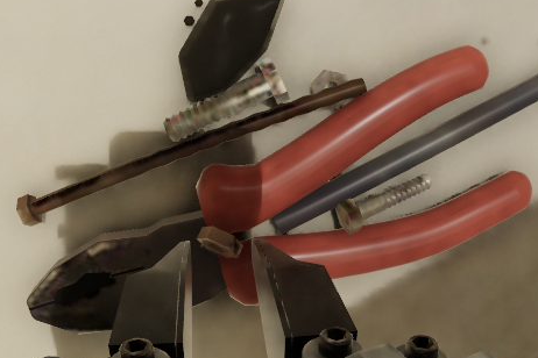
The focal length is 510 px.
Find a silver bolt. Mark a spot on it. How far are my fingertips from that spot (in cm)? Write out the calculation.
Where the fingertips would meet: pixel (220, 248), depth ≈ 14.2 cm
Silver bolt: pixel (264, 81), depth ≈ 14.0 cm
Ahead = object depth - fingertip depth = 14.0 - 14.2 = -0.2 cm
Right of the fingertips ≈ 1.3 cm
Down from the fingertips ≈ -4.7 cm
Straight-line distance = √(ahead² + right² + down²) = √((-0.2)² + 1.3² + (-4.7)²) = 4.9 cm
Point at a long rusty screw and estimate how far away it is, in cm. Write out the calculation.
Location: (285, 112)
Opposite edges: (18, 214), (366, 90)
Span in the image = √((366 - 18)² + (214 - 90)²) = 369 px
Real span ≈ 11.3 cm
Depth = focal length · real span / span in the image = 510 · 11.3 / 369 = 15.6 cm
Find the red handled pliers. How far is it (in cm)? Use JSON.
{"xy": [93, 296], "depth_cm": 16.5}
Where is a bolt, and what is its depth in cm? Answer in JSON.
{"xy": [354, 217], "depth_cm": 15.0}
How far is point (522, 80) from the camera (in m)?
0.15
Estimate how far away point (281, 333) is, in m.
0.09
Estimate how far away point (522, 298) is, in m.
0.18
